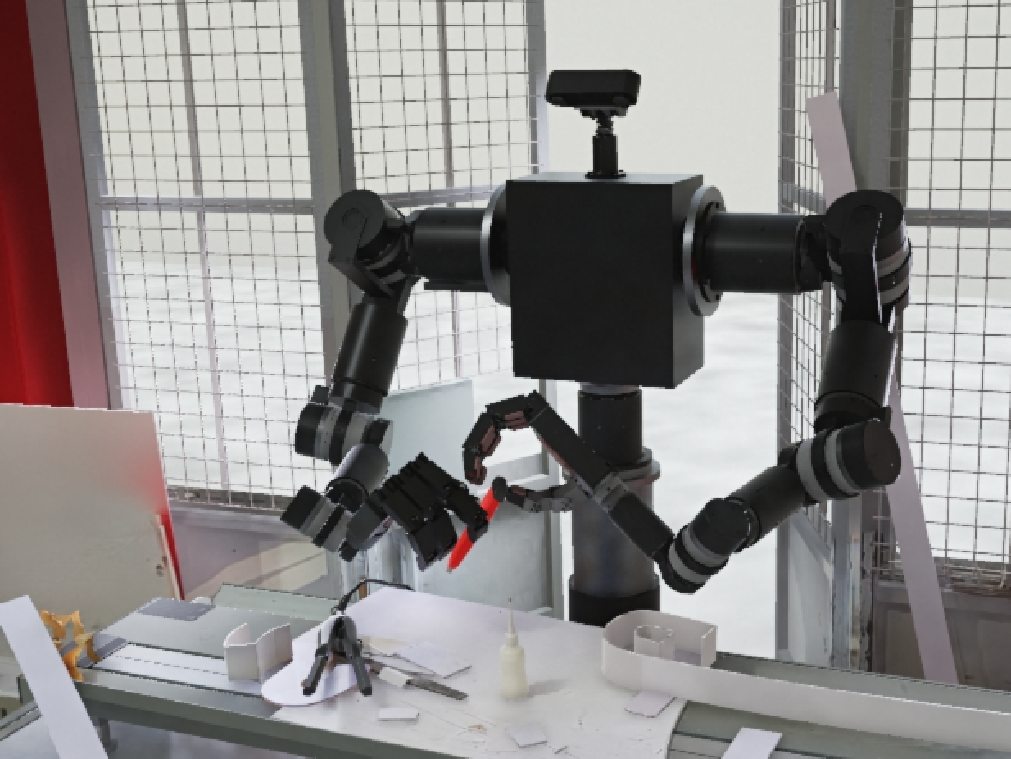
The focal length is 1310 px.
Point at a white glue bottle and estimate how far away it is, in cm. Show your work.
Location: (510, 674)
Edge pixels: (514, 646), (514, 698)
Apparent size = 698 − 646 = 52 px
Real size ≈ 7.0 cm
Depth = focal length × real size / apparent size = 1310 × 7.0 / 52 = 176.3 cm
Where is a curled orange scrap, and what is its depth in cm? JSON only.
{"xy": [81, 640], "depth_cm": 181.8}
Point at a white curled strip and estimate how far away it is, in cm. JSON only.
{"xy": [657, 664], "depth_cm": 171.3}
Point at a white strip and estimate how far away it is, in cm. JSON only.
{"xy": [51, 676], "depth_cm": 176.0}
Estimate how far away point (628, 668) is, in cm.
173.6
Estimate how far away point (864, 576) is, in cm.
252.5
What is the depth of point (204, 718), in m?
1.690
